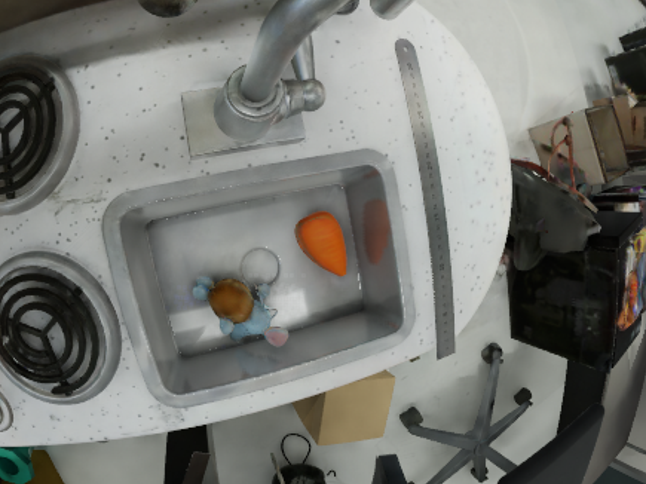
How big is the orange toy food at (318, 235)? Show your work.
Physical size ≈ 6.5 cm
Opposite edges: (311, 213), (331, 272)
Apparent size = √((331 - 311)² + (272 - 213)²) = 62 px
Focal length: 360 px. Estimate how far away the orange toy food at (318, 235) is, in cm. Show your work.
Depth = focal length · physical size / apparent size = 360 · 6.5 / 62 = 37.7 cm
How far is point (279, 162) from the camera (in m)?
0.284
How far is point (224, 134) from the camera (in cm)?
25.5
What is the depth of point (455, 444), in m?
0.906
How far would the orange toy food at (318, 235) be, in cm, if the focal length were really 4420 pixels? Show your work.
Depth = focal length · physical size / apparent size = 4420 · 6.5 / 62 = 463.4 cm
